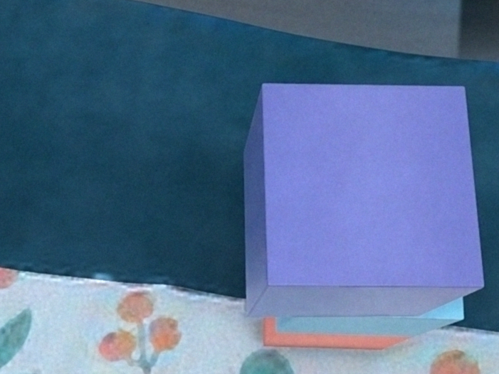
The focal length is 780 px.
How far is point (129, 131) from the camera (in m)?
0.484
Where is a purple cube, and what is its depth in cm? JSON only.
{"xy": [319, 194], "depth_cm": 25.8}
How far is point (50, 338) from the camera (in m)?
0.447
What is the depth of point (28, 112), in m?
0.483
